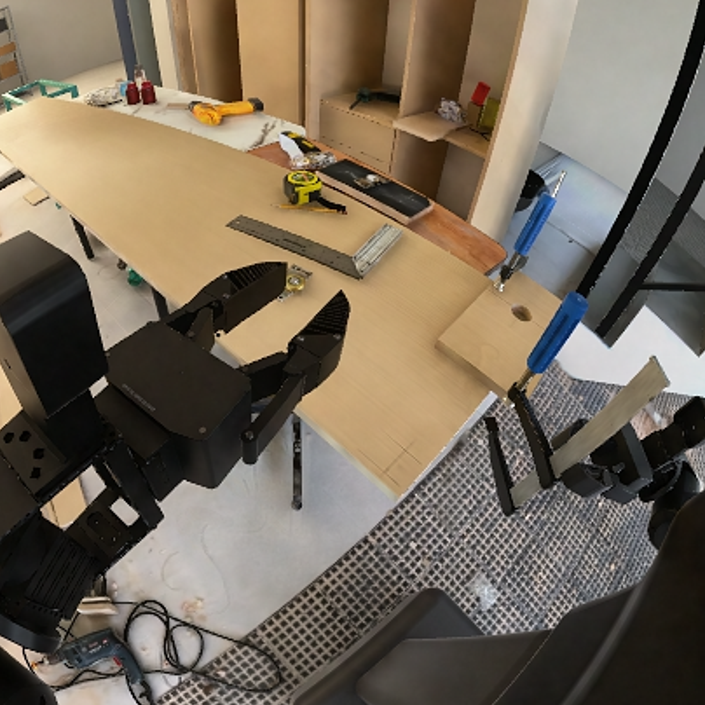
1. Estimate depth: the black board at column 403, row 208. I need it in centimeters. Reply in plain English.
In this image, the depth of the black board at column 403, row 208 is roughly 77.4 cm.
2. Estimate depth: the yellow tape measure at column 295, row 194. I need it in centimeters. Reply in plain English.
In this image, the depth of the yellow tape measure at column 295, row 194 is roughly 70.0 cm.
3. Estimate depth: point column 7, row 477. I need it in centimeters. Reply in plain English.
In this image, the depth of point column 7, row 477 is roughly 11.3 cm.
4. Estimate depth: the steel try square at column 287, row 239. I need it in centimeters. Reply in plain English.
In this image, the depth of the steel try square at column 287, row 239 is roughly 64.7 cm.
